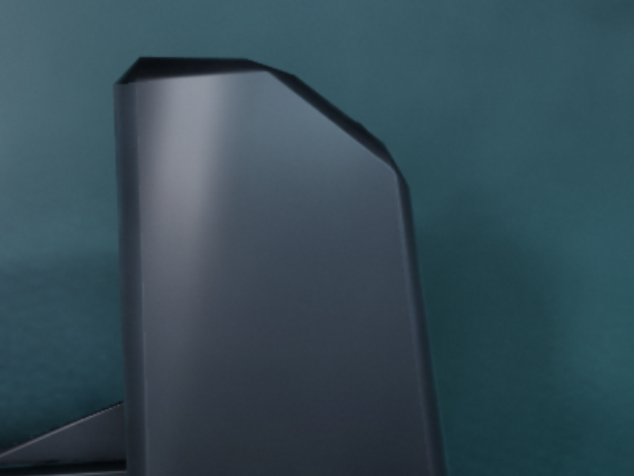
Which is closest to the camera between the spot at pixel (24,467) and the spot at pixel (114,254)?

the spot at pixel (24,467)

depth of the spot at pixel (324,251)
Answer in mm.

45 mm

Say the depth of the spot at pixel (57,116). Answer in mm.

122 mm

quick q: the spot at pixel (409,11) under 50 mm from the cam? (yes/no)

no

camera to the spot at pixel (38,3) distance pls
Answer in mm.

121 mm

i need the depth for the spot at pixel (547,370)
Answer in mm.

131 mm

